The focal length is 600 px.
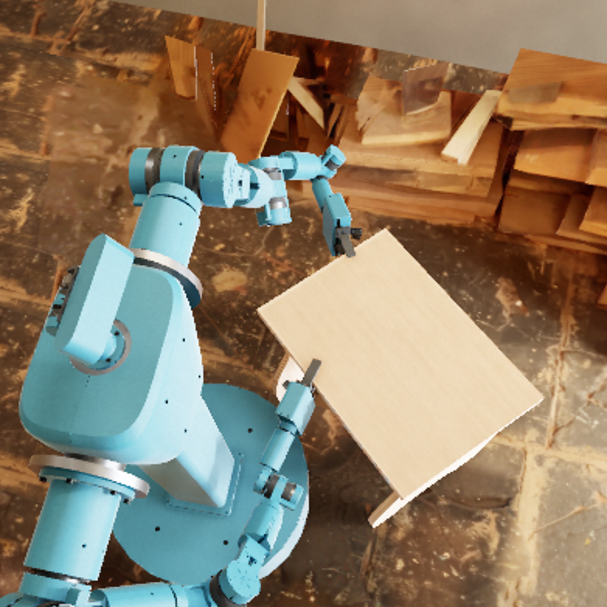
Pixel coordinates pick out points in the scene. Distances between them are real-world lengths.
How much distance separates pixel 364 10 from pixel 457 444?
6.380ft

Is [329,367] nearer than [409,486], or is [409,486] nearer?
[409,486]

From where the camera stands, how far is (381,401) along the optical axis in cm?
136.7

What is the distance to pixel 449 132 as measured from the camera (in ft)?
6.758

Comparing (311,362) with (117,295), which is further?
(311,362)

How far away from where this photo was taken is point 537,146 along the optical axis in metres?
1.988

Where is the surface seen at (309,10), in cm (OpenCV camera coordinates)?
(1.8, -118.9, 267.0)

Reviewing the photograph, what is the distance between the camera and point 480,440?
131.8 centimetres

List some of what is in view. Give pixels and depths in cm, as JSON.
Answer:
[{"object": "cream curved wooden stool", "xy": [367, 337], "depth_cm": 144.7}]

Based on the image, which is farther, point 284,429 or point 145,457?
point 284,429

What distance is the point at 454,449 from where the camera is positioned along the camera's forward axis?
130.9 cm

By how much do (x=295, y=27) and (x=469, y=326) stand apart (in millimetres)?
1840

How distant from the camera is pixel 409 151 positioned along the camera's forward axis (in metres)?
2.087

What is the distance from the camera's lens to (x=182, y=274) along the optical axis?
95.6 cm

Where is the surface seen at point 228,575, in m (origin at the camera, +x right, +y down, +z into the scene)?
(-0.132, 0.483, 1.016)

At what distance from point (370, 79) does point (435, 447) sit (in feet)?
4.733

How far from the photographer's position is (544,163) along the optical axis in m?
1.955

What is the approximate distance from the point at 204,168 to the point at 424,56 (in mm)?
1911
